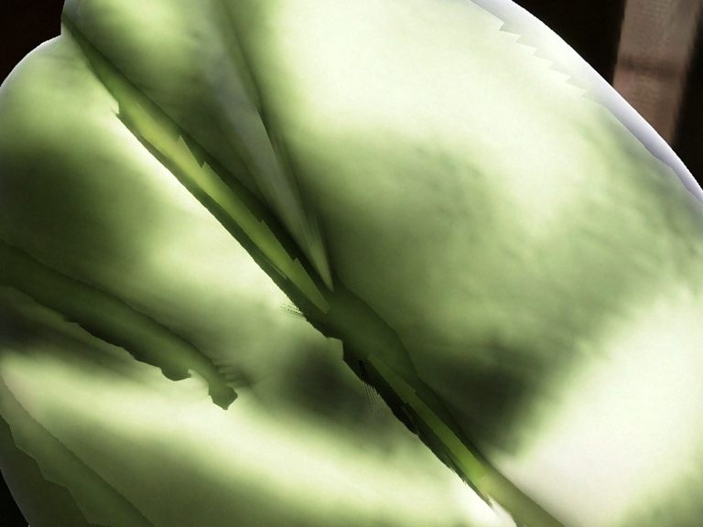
[request] What distance separates the point at [410, 90] from the camera?
[A] 4.4 centimetres [B] 2.4 centimetres [C] 8.1 centimetres
[reply] [A] 4.4 centimetres
[request] Depth estimate for the point at [52, 210], please.
[A] 9.7 centimetres [B] 4.5 centimetres
[reply] [B] 4.5 centimetres
[request] If I'm looking through this camera, how far away is the point at [202, 181]?
[A] 7.6 centimetres [B] 4.5 centimetres [C] 2.6 centimetres
[reply] [B] 4.5 centimetres
[request] the depth at the point at [32, 232]?
[A] 4.6 centimetres [B] 2.5 centimetres [C] 8.5 centimetres [D] 15.8 centimetres
[reply] [A] 4.6 centimetres
[request] Please compute the straight-line distance between the point at [448, 27] and the point at [622, 477].
[A] 2.8 centimetres [B] 0.6 centimetres [C] 1.3 centimetres [D] 6.1 centimetres
[reply] [A] 2.8 centimetres
[request] Camera-to-point at [622, 477] range?
[A] 7.7 centimetres [B] 2.1 centimetres [C] 14.6 centimetres [D] 4.1 centimetres
[reply] [D] 4.1 centimetres
[request] Looking at this photo, what's the depth of the point at [74, 196]?
[A] 1.1 centimetres [B] 2.2 centimetres [C] 4.5 centimetres
[reply] [C] 4.5 centimetres
